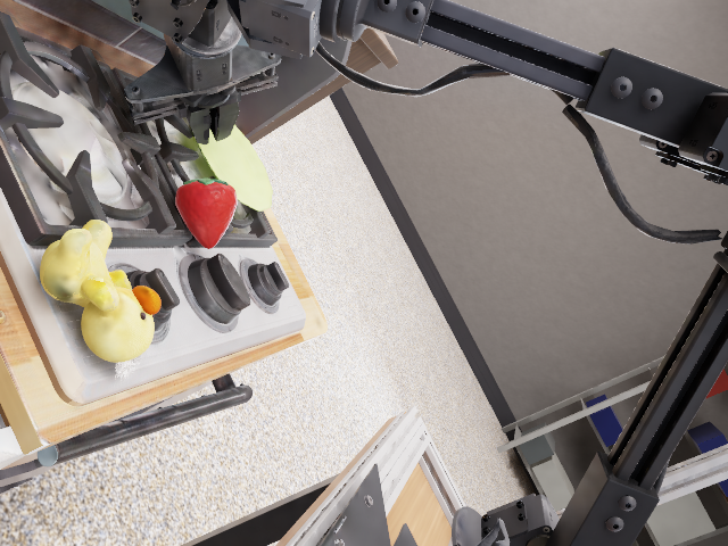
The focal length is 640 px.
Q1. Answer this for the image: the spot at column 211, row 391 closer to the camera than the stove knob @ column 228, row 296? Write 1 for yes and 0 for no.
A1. 0

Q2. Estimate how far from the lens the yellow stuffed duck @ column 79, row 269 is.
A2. Roughly 28.1 centimetres from the viewpoint.

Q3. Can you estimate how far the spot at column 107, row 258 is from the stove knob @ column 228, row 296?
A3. They're about 8.9 centimetres apart.

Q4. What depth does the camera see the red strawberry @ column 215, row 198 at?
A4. 41.1 centimetres, roughly.

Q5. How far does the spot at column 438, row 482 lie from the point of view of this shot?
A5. 68.2 centimetres from the camera.

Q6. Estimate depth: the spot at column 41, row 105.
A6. I'd estimate 35.5 centimetres.

